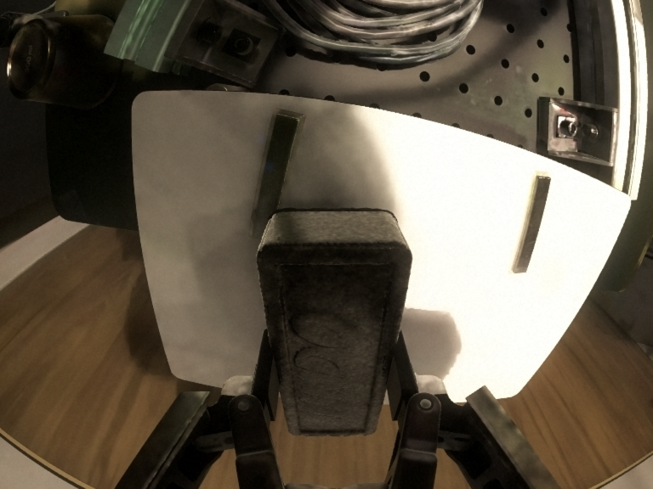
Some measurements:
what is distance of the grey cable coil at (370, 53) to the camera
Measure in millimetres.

136 millimetres.

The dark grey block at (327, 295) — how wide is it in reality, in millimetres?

49 millimetres.

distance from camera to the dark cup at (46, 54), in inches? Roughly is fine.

3 inches.

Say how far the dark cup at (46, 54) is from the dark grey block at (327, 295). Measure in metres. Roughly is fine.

0.19 metres.

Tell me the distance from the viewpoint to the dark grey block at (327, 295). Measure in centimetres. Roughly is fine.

10 centimetres.

